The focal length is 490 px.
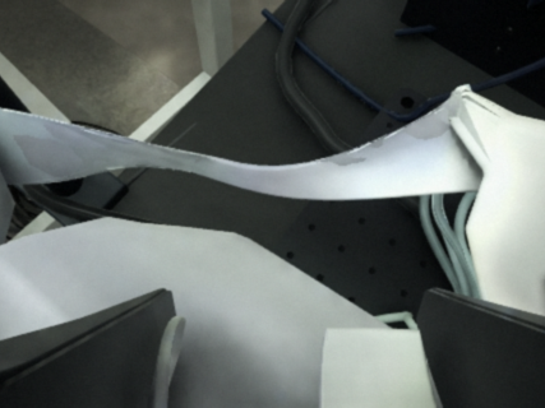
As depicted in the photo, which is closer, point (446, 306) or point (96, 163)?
point (446, 306)

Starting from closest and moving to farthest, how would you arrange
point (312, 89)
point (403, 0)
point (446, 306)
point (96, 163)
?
point (446, 306), point (96, 163), point (312, 89), point (403, 0)

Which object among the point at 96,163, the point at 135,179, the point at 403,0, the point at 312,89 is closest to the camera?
the point at 96,163

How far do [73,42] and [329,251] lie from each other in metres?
1.186

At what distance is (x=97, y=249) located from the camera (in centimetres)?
14.5

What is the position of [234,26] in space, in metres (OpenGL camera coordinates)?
(-0.102, 0.475, -1.315)

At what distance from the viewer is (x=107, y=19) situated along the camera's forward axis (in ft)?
4.297

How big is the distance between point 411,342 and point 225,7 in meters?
0.838

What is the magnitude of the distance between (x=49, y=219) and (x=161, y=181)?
0.640 metres

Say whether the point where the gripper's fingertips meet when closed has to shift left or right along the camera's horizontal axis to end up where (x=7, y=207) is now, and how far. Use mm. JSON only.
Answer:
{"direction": "left", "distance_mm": 101}

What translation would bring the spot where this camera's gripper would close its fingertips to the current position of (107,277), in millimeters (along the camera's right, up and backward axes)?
(-49, 3, -20)

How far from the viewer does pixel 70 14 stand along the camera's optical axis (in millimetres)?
1311

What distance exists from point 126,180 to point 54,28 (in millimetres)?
1131

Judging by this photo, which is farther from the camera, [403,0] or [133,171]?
[403,0]

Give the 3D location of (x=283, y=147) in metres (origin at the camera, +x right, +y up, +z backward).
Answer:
(0.009, 0.044, -0.380)

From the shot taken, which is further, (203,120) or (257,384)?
(203,120)

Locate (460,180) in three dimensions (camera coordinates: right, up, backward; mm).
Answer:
(68, 9, -181)

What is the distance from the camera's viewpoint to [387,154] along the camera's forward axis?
0.184 metres

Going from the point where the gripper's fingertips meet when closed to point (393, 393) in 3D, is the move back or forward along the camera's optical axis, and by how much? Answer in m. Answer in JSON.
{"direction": "back", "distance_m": 0.021}

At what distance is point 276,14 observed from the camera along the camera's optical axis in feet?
1.384

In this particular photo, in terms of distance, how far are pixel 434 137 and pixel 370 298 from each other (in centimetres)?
17.4

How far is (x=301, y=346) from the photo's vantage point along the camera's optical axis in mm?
133

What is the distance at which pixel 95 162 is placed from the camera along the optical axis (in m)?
0.176

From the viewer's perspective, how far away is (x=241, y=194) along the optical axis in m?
0.366

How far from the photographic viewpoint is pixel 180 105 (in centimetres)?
100.2

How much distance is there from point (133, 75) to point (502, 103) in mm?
1040

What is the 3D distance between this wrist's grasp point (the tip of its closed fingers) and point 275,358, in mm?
20
